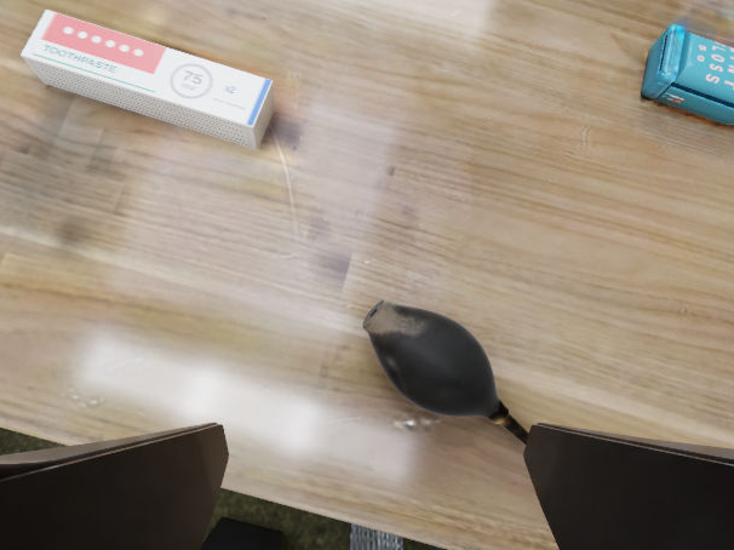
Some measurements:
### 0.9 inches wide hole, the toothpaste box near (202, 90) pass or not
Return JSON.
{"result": false}

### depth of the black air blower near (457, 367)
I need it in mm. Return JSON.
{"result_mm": 256}

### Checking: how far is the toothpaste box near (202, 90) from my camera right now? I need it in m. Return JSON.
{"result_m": 0.299}

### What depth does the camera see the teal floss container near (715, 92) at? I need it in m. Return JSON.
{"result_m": 0.340}

